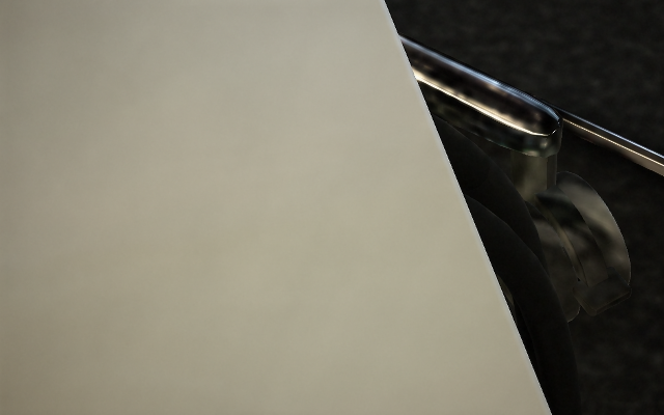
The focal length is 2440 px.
Give me the range from the camera to pixel (552, 382). (in m) Number only. 0.58
Depth estimate for pixel (420, 16), please. (in m) Number only. 1.42
How far into the scene is pixel (656, 126), counting from the camera (m)? Number only. 1.36
From this vantage point, how far off is pixel (604, 176) (m)? Number only. 1.34
Given pixel (470, 201) and pixel (643, 229), return the one closer to the camera. pixel (470, 201)
What's the camera depth reading for pixel (570, 74) (m)? Number only. 1.39
